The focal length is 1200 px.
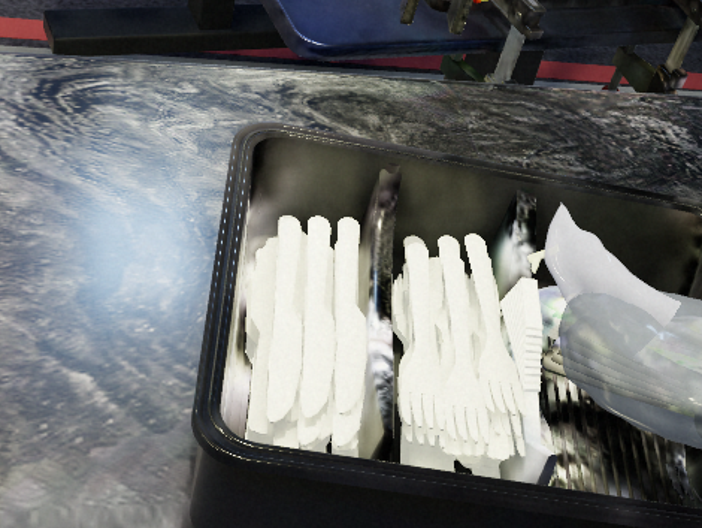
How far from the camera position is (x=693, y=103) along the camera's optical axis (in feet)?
3.129

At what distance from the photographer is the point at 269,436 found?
1.951 ft

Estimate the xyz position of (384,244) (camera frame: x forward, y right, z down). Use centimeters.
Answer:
(68.2, 1.9, -1.1)

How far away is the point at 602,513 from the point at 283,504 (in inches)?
5.66

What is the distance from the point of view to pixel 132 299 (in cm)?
67.5

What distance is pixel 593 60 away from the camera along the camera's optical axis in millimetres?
2578

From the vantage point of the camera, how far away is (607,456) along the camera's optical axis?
662 mm

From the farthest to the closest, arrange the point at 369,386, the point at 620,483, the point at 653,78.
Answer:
1. the point at 653,78
2. the point at 620,483
3. the point at 369,386

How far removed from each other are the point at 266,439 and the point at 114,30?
1.612 meters

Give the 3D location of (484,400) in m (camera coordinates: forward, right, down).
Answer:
(0.614, 0.068, 0.070)

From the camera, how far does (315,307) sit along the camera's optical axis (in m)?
0.639

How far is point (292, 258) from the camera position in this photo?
26.09 inches

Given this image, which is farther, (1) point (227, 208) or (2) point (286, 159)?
(2) point (286, 159)

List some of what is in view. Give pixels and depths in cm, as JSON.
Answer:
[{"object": "disposable fork", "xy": [504, 376], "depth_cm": 63.0}, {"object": "disposable knife", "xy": [290, 340], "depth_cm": 61.9}]

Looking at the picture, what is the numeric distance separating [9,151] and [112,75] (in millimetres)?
108

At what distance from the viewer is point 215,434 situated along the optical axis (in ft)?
1.710

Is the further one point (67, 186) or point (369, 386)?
point (67, 186)

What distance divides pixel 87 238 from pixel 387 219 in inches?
6.93
